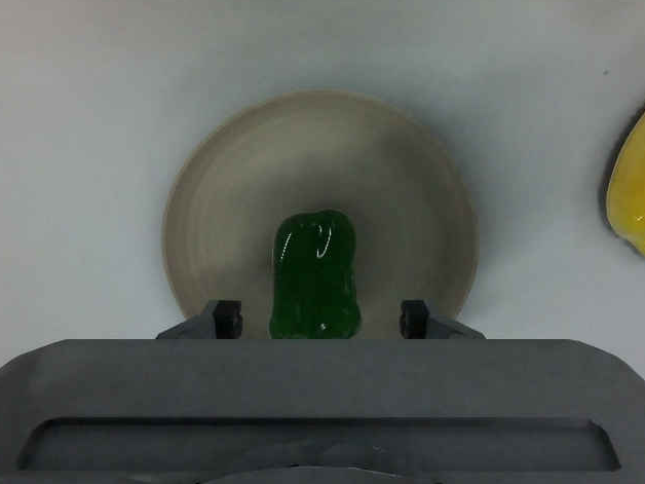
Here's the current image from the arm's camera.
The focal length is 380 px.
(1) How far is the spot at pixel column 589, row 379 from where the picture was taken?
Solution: The spot at pixel column 589, row 379 sits about 11.3 centimetres away.
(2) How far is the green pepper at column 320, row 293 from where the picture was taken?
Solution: The green pepper at column 320, row 293 sits about 24.4 centimetres away.
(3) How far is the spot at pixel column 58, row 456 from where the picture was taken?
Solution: The spot at pixel column 58, row 456 sits about 9.1 centimetres away.
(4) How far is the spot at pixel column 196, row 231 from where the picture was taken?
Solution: The spot at pixel column 196, row 231 sits about 28.6 centimetres away.
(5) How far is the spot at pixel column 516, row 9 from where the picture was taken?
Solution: The spot at pixel column 516, row 9 sits about 24.5 centimetres away.
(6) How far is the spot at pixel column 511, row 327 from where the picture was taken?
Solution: The spot at pixel column 511, row 327 sits about 32.1 centimetres away.
